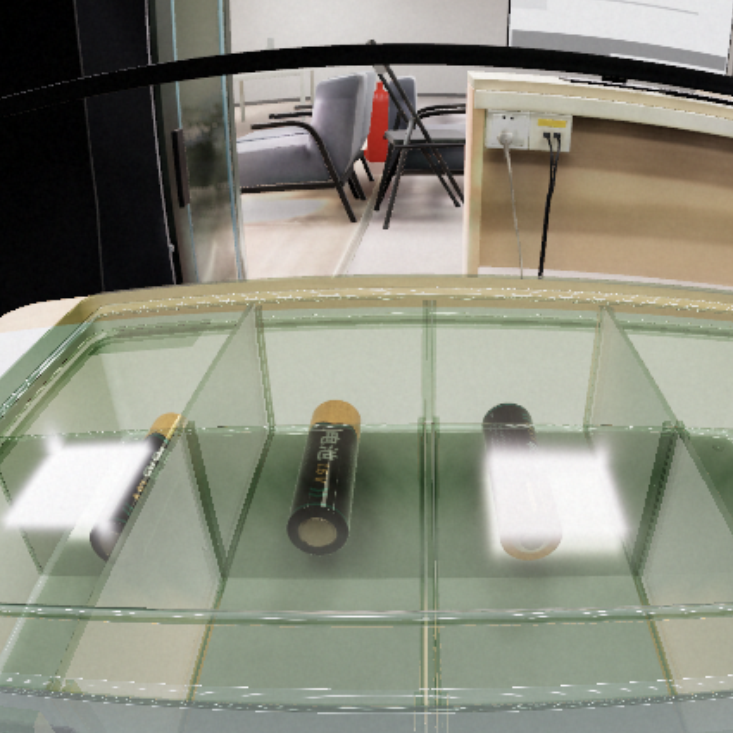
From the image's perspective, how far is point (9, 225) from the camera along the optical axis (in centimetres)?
118.2

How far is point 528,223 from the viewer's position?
145.5 centimetres

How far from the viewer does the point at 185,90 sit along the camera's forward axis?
4.667 ft

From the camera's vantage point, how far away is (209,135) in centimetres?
160.9

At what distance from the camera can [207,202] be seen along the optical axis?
5.333ft

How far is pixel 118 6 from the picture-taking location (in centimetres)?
111.6

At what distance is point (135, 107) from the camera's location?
122.0 centimetres

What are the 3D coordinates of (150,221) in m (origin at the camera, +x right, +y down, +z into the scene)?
(-0.437, -0.305, 1.326)

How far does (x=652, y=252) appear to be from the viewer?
4.736ft

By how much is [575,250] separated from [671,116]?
14.81 inches

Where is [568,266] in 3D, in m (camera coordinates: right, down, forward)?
(0.445, -0.237, 1.487)

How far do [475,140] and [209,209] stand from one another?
66.0 cm

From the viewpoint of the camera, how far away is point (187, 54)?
1409mm

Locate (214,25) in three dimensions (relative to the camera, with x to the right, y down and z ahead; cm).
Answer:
(-40.1, -87.3, 156.8)
